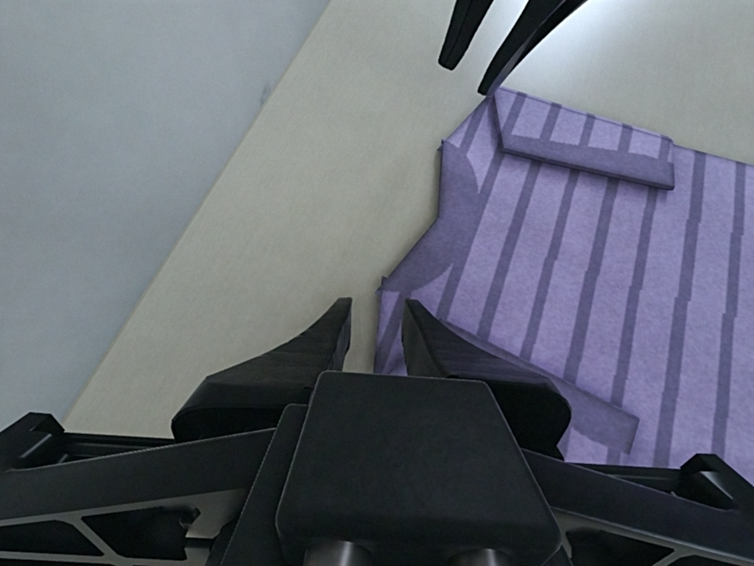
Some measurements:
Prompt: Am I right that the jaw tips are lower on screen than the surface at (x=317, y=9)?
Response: Yep.

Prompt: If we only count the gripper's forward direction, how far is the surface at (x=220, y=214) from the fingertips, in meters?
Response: Something like 0.070 meters.

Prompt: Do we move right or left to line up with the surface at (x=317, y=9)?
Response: Left.

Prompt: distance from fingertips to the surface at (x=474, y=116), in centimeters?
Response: Distance is 17.1 centimeters.

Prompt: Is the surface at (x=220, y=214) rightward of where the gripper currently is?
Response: nope

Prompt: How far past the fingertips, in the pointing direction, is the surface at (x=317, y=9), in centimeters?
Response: Looks like 19.8 centimeters.

